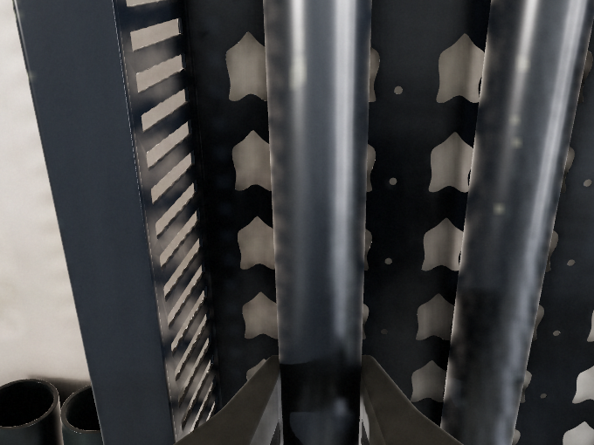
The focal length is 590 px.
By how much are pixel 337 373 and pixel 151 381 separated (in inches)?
1.40

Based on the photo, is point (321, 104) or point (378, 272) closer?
point (321, 104)

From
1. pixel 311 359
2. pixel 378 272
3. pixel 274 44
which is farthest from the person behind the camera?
pixel 378 272

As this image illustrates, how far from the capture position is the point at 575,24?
94mm

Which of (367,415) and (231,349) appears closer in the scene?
(367,415)

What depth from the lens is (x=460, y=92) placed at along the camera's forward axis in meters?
0.119

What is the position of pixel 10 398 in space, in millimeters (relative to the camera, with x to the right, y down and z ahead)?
(-73, 45, 153)

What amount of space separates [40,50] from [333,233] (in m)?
0.053

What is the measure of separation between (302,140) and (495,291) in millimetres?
52

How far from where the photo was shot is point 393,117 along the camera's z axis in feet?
0.395

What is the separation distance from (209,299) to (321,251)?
1.74 inches

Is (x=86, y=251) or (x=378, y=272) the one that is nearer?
(x=86, y=251)

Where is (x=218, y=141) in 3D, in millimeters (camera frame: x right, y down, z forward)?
(-16, -17, 125)

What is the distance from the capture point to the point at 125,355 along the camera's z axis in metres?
0.110

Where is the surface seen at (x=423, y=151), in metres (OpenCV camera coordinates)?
(0.027, -0.015, 0.123)

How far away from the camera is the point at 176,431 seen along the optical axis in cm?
12.0

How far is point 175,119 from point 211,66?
1.6 cm

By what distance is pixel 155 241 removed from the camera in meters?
0.104

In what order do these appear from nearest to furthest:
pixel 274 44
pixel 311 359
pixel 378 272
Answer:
pixel 274 44 < pixel 311 359 < pixel 378 272

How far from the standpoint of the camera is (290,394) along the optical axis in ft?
0.393

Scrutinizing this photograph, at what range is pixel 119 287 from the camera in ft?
0.341

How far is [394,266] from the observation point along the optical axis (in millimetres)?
135

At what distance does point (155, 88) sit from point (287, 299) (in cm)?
4.4
